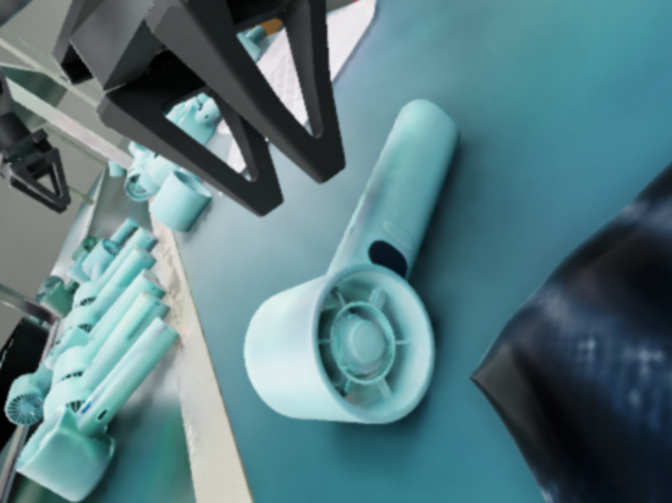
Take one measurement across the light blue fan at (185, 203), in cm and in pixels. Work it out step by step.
Physical size ≈ 5.2 cm
Opposite edges: (161, 188), (201, 214)
Size in the image = √((201 − 161)² + (214 − 188)²) = 48 px
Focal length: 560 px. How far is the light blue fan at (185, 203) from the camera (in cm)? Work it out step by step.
Distance = focal length × physical size ÷ size in the image = 560 × 5.2 ÷ 48 = 60.7 cm
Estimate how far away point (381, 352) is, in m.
0.197
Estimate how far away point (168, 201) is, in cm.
61.5
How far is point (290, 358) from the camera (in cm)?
18.9
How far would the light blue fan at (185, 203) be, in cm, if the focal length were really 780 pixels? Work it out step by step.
Distance = focal length × physical size ÷ size in the image = 780 × 5.2 ÷ 48 = 84.5 cm
